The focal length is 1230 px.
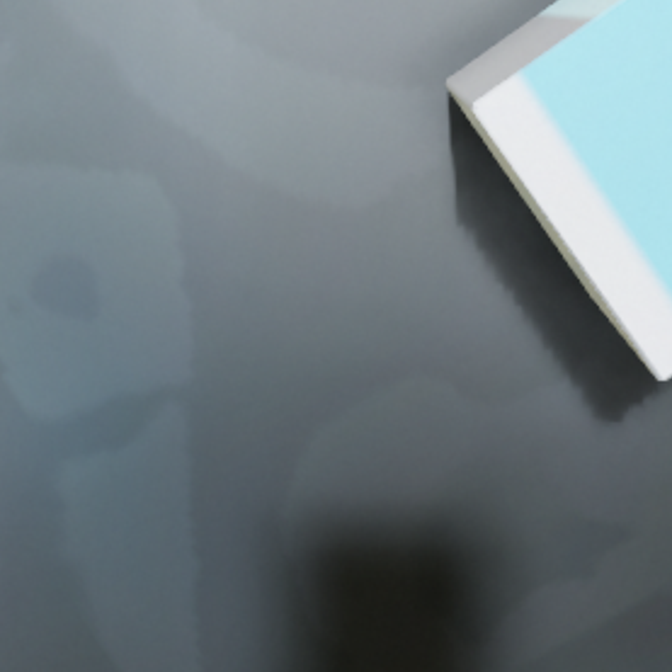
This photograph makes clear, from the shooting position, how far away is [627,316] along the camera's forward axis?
131mm

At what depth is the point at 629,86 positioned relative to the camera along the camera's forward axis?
0.124 metres

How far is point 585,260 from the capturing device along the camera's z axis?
0.129 m

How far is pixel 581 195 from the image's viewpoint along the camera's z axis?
5.01 inches

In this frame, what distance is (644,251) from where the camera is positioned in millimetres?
129

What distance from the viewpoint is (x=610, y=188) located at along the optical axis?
127 mm

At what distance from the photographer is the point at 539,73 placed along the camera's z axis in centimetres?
12.4

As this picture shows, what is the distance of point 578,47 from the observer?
123 mm
